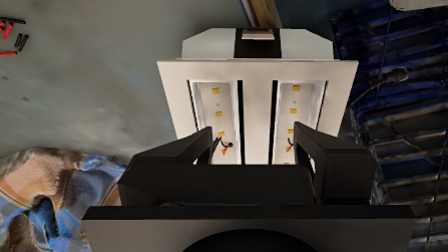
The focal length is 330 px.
fingertip distance (the spot at pixel column 84, row 239):
196 mm
approach-axis distance from the jaw tips to the spot at pixel column 279, row 30:
19 mm
lateral and vertical gripper move to the spot at pixel column 213, row 16:
23 mm to the left, then 67 mm up
alignment offset from the tool axis to the spot at pixel column 279, row 30:
16 mm to the right, then 59 mm up
sensor-to-spot at pixel column 213, row 16 distance:
192 mm
